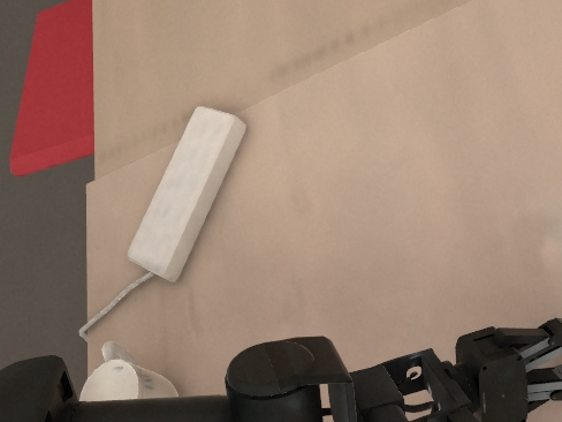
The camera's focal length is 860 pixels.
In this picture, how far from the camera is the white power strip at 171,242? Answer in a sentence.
The camera sees the white power strip at 171,242 at a depth of 44.7 in.
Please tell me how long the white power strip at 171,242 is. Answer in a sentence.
Based on the photo, the length of the white power strip at 171,242 is estimated at 9.3 in.
